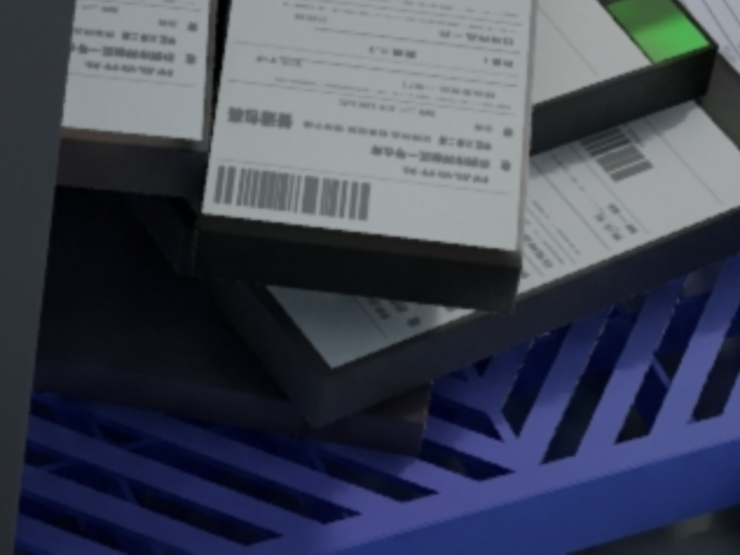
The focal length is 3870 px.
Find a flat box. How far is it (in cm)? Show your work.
Location: (429, 195)
Opposite edges: (220, 63), (531, 98)
Apparent span = sqrt((531 - 220)**2 + (98 - 63)**2) = 313 px
Actual span ~ 7.9 cm
Distance from the camera = focal length * actual span / apparent span = 3870 * 7.9 / 313 = 97.7 cm
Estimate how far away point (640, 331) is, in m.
1.03
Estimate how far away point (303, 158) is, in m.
0.95
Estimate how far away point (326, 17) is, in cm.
99.1
